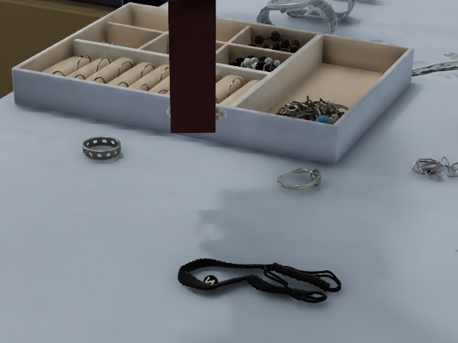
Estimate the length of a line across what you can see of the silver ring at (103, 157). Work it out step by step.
Actual size ≈ 2.2 cm
Edges: (82, 147), (120, 147)
Apparent size = 120 − 82 = 38 px
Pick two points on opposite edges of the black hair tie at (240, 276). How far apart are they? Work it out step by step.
Actual size ≈ 7.8 cm
Edges: (179, 269), (341, 288)
Apparent size = √((341 − 179)² + (288 − 269)²) = 163 px
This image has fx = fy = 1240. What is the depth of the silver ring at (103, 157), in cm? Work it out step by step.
Depth = focal length × actual size ÷ apparent size = 1240 × 2.2 ÷ 38 = 71.8 cm
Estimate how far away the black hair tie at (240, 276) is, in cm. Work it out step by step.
Depth = focal length × actual size ÷ apparent size = 1240 × 7.8 ÷ 163 = 59.3 cm
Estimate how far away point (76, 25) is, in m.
2.41
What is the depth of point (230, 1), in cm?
97.8
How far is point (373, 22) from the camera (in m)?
0.94
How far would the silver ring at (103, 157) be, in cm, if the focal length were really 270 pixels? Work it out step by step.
Depth = focal length × actual size ÷ apparent size = 270 × 2.2 ÷ 38 = 15.6 cm
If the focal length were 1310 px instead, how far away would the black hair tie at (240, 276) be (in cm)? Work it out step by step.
Depth = focal length × actual size ÷ apparent size = 1310 × 7.8 ÷ 163 = 62.7 cm
